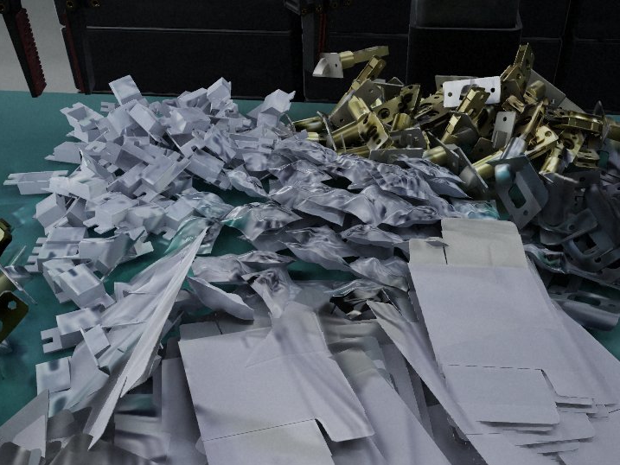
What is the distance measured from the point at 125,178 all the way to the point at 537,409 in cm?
42.9

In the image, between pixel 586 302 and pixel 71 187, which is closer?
pixel 586 302

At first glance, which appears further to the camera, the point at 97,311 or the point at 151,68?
the point at 151,68

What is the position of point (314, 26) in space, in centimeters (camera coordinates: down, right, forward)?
(-22.7, 0.5, 75.3)

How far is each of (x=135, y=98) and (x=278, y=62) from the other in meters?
0.992

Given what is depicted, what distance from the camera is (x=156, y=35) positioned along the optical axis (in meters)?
1.687

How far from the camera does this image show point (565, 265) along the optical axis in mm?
569

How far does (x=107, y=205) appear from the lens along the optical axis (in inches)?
25.14

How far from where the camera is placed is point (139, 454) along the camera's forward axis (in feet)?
1.385

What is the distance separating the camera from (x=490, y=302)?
0.517 metres

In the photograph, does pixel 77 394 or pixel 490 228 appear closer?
pixel 77 394

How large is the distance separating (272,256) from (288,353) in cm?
11.4

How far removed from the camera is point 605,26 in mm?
1520

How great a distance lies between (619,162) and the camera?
27.39 inches

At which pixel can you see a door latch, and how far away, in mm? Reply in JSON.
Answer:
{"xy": [327, 60], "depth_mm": 773}

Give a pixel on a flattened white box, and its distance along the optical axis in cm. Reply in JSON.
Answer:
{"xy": [492, 259], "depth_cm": 55.4}

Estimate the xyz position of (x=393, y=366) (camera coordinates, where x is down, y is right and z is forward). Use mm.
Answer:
(93, 59, 478)

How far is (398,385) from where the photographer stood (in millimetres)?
464

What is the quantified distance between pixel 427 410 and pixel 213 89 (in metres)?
0.467
